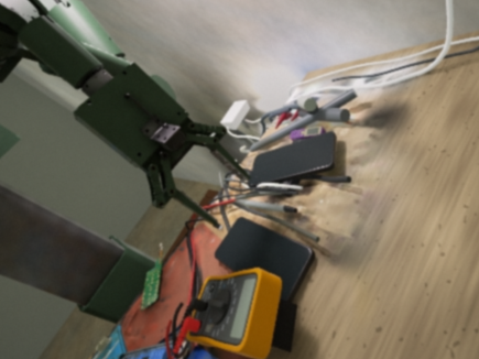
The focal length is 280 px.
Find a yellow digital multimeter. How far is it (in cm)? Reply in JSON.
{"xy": [245, 313], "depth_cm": 27.9}
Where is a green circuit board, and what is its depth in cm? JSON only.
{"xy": [148, 294], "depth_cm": 48.6}
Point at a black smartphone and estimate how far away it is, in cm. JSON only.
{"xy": [318, 158], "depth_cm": 43.9}
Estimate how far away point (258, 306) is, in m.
0.274
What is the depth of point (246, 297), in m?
0.291
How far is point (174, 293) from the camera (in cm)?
46.5
